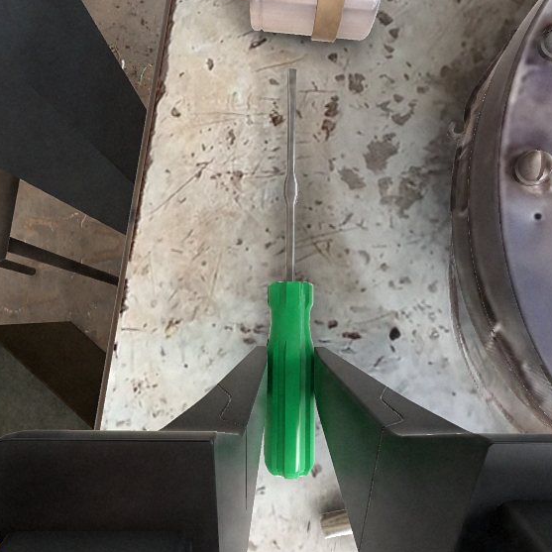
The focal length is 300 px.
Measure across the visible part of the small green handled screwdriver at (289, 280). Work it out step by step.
Physical span ≈ 14.6 cm
Edge pixels: (289, 68), (289, 479)
Apparent span = 479 - 68 = 411 px
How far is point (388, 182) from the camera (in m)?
0.13
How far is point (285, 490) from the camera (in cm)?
12.6
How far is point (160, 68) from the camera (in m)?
0.13
